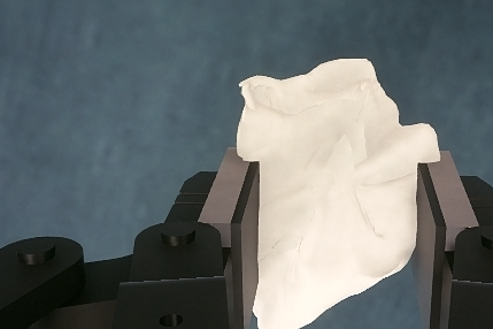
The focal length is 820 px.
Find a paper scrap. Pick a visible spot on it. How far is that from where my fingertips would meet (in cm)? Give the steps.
Where the fingertips would meet: pixel (337, 209), depth ≈ 15.6 cm
Paper scrap: pixel (306, 150), depth ≈ 14.9 cm
Forward = object depth − fingertip depth = 14.9 − 15.6 = -0.7 cm
Right of the fingertips ≈ -0.6 cm
Down from the fingertips ≈ -1.1 cm
Total distance = √(forward² + right² + down²) = √((-0.7)² + (-0.6)² + (-1.1)²) = 1.4 cm
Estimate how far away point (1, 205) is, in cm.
22.0
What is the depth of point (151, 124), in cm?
21.3
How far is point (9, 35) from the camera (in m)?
0.204
